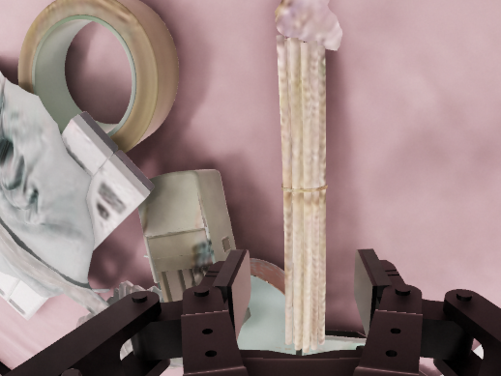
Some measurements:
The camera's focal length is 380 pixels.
the surface at x=103, y=136 side-to-side offset from the gripper axis: 11.8 centimeters left
the tape roll near x=146, y=25 relative offset (hand frame): 8.7 centimeters left, 11.6 centimeters up, 6.1 centimeters forward
fingertips to the white long box near x=108, y=172: 13.2 centimeters
offset from gripper axis to the surface at x=62, y=97: 16.8 centimeters left, 8.1 centimeters up
Wrist-cam up/down from the tool axis toward the surface at x=48, y=151: up
